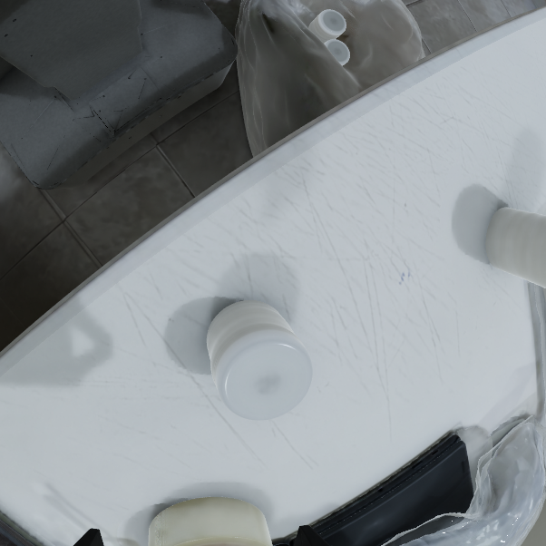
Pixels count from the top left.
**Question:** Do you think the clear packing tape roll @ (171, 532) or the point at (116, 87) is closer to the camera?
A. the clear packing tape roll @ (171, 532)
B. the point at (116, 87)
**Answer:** A

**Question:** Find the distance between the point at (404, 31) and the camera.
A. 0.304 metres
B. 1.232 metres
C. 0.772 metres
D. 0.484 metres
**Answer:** D

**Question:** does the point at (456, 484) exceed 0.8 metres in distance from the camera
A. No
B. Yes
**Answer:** A

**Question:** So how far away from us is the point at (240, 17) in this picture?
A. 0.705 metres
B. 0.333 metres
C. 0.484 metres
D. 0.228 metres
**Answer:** A

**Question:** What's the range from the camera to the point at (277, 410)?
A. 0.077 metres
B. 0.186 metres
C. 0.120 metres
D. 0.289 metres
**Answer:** B

